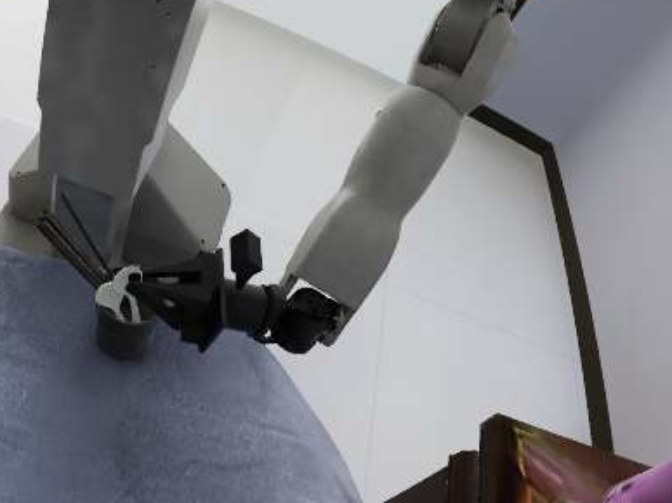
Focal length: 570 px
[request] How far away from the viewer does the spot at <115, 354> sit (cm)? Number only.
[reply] 66.6
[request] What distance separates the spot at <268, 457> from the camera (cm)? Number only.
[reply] 68.3
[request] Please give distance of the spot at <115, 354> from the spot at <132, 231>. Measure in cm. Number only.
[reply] 50.8
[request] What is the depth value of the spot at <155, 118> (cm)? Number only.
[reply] 72.1
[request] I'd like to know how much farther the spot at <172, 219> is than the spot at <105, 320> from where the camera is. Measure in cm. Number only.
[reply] 49.6
